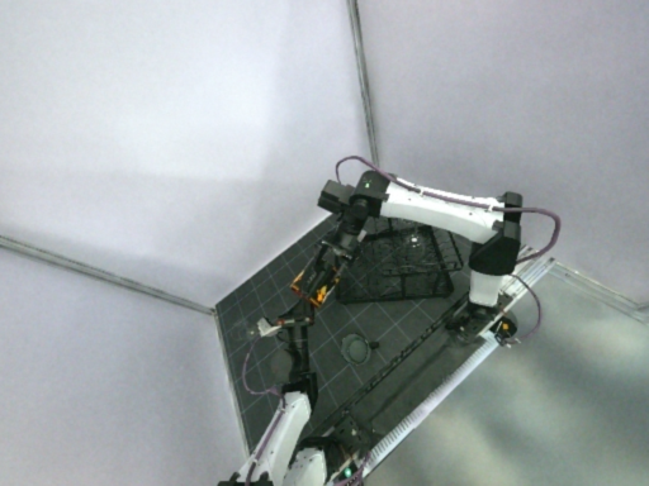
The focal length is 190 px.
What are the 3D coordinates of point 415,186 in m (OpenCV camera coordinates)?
(0.162, -0.101, 0.348)

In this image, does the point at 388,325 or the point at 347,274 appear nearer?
the point at 388,325

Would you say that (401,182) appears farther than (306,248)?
No

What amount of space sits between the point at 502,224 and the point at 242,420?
37.68 inches

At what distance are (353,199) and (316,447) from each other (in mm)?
580

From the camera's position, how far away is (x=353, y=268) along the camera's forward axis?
874mm

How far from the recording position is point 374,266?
2.774 feet

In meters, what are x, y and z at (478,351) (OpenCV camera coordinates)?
(0.464, 0.326, 0.586)

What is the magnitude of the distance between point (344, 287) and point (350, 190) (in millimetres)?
518

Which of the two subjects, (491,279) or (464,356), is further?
(464,356)

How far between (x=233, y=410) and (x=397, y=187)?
983 mm

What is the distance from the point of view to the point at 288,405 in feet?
1.373

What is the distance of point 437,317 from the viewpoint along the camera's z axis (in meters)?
0.668

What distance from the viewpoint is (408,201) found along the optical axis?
1.103 ft

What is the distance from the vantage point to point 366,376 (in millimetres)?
645

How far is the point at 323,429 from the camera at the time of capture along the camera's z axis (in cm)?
62.6

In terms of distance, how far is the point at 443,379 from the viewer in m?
0.579
